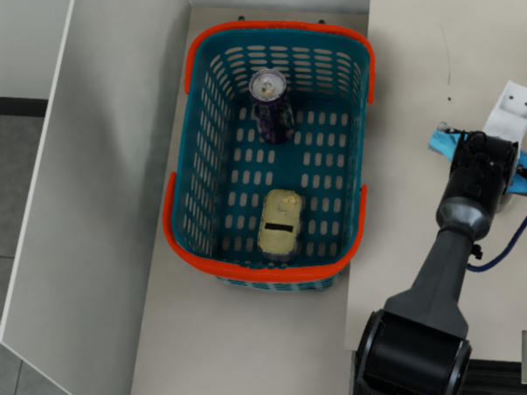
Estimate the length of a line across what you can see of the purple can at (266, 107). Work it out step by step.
Physical size ~ 5.6 cm
Endpoints: (253, 110), (289, 103)
Apparent size = sqrt((289 - 253)**2 + (110 - 103)**2) = 37 px
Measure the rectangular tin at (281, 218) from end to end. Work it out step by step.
Physical size ~ 10.6 cm
Endpoints: (274, 260), (286, 190)
Apparent size = sqrt((286 - 274)**2 + (260 - 190)**2) = 71 px
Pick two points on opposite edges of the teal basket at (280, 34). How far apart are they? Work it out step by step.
Physical size ~ 25.5 cm
Endpoints: (180, 144), (361, 164)
Apparent size = sqrt((361 - 180)**2 + (164 - 144)**2) = 182 px
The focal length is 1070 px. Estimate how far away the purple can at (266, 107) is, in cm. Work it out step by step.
Distance = focal length * physical size / apparent size = 1070 * 5.6 / 37 = 161.9 cm
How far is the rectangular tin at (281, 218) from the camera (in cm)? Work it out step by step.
Distance = focal length * physical size / apparent size = 1070 * 10.6 / 71 = 159.7 cm
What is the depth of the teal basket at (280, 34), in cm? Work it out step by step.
Distance = focal length * physical size / apparent size = 1070 * 25.5 / 182 = 149.9 cm
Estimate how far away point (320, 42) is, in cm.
158.2
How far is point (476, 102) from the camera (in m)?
1.56
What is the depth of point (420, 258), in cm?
146.0
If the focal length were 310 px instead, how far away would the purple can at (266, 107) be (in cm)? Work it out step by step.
Distance = focal length * physical size / apparent size = 310 * 5.6 / 37 = 46.9 cm
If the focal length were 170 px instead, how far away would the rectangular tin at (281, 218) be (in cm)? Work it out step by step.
Distance = focal length * physical size / apparent size = 170 * 10.6 / 71 = 25.4 cm
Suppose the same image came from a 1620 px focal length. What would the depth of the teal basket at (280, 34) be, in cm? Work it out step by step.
Distance = focal length * physical size / apparent size = 1620 * 25.5 / 182 = 227.0 cm
